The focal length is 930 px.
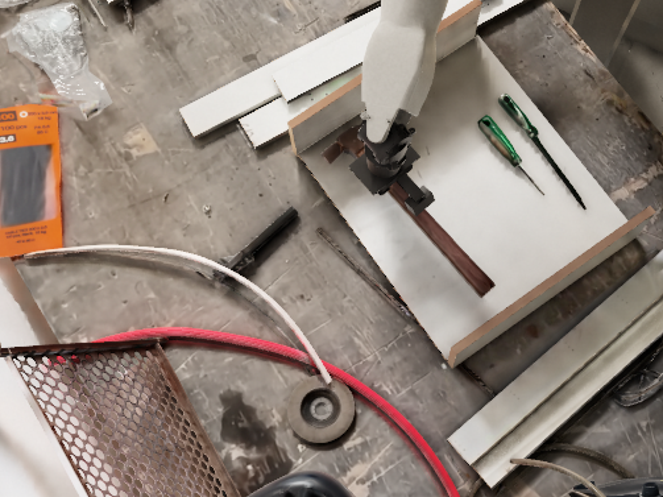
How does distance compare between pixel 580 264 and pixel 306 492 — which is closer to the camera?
pixel 306 492

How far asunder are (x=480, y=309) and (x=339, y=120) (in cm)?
42.4

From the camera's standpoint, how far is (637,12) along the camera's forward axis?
7.130ft

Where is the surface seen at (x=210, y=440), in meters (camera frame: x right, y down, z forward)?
(-0.203, 0.323, 1.570)

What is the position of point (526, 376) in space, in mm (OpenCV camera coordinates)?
(332, 218, 1563)

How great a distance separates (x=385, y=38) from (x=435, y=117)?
1.146 feet

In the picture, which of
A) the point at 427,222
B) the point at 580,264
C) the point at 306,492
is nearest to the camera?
the point at 306,492

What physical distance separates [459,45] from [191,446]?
34.02 inches

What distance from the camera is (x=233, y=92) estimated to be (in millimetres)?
1737

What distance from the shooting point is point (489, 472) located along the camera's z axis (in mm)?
1520

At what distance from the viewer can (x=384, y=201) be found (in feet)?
5.45

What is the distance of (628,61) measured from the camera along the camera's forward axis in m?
2.27

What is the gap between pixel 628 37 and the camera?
7.477 ft

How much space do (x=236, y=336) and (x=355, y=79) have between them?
48.9 cm

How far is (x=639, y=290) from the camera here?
157.7 cm

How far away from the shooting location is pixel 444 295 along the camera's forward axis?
1608 millimetres

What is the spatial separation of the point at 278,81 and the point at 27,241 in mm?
537

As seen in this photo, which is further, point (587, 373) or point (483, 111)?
point (483, 111)

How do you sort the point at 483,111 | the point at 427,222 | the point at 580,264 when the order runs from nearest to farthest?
the point at 580,264
the point at 427,222
the point at 483,111

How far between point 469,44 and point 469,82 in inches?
3.06

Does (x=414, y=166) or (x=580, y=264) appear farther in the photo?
(x=414, y=166)

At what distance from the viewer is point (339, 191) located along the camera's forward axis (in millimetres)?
1674

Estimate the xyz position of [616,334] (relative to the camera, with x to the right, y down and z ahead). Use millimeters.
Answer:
(483, 145, 1552)
